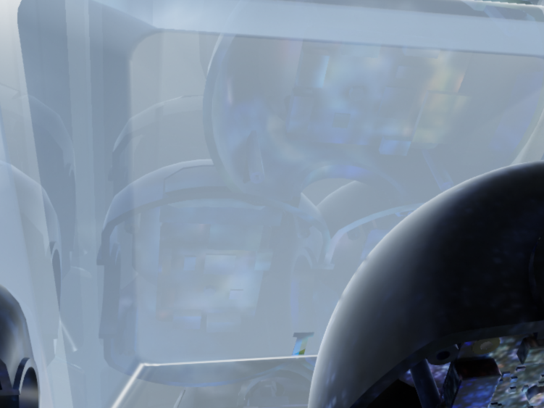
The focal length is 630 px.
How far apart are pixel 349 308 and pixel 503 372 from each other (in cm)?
3.2

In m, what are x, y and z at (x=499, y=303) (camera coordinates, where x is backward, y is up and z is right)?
(-0.088, -0.014, 0.032)

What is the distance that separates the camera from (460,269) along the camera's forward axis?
0.307 feet

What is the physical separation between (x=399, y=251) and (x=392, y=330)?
0.055 ft

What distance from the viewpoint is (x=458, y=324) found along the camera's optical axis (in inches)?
3.37

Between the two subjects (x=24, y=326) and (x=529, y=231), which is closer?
(x=529, y=231)

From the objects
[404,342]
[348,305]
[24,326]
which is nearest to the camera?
[404,342]

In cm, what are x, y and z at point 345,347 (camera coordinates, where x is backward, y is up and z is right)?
(-10.1, -2.3, 1.2)

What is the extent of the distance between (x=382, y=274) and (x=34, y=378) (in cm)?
14.6

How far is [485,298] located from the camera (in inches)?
3.51

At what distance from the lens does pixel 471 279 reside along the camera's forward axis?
0.302ft

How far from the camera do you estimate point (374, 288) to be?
0.10m

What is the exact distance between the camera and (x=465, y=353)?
10.8 centimetres

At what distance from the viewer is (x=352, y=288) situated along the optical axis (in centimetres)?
11.3

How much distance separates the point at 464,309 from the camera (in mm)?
88

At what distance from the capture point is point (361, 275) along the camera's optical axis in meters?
0.11

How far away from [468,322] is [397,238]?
26mm

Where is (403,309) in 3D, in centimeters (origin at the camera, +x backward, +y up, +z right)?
(-9.2, -1.5, 1.9)

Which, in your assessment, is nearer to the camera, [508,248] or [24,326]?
[508,248]

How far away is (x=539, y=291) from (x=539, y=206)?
0.02 metres

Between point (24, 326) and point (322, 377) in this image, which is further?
point (24, 326)

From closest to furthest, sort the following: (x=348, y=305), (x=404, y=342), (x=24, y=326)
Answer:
(x=404, y=342)
(x=348, y=305)
(x=24, y=326)
